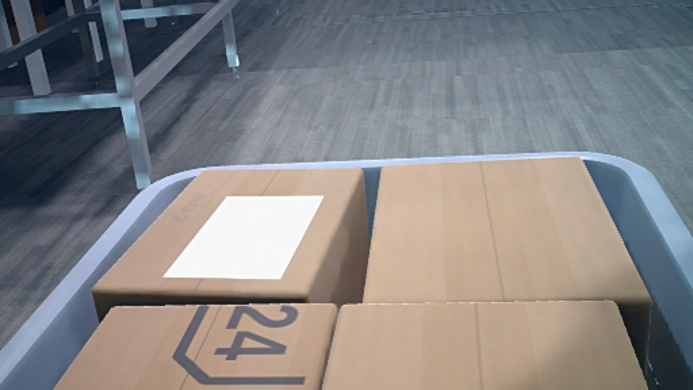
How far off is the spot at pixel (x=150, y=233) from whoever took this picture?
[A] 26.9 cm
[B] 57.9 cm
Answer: [B]
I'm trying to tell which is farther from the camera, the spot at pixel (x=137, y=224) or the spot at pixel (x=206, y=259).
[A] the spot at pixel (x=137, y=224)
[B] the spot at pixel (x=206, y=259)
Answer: [A]
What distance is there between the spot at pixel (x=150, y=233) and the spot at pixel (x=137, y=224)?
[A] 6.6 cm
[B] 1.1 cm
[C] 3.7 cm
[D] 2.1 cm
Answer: [A]
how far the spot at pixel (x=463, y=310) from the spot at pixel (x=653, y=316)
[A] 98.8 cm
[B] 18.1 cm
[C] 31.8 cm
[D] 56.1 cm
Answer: [B]
